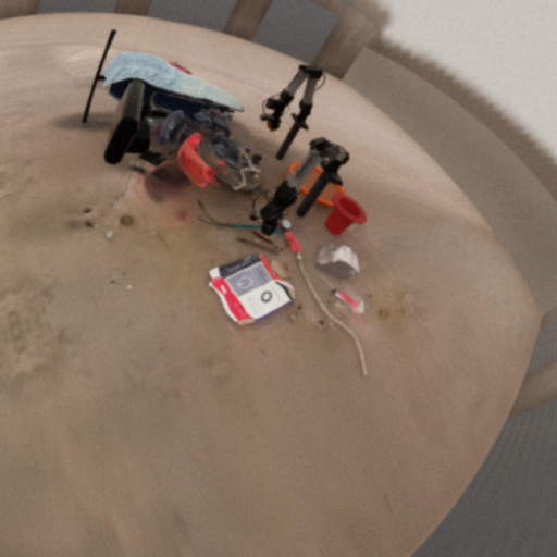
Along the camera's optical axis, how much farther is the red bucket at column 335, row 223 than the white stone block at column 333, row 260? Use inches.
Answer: 9.7
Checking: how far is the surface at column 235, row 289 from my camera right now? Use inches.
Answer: 41.5
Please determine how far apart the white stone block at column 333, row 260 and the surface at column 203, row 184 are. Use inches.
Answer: 27.7
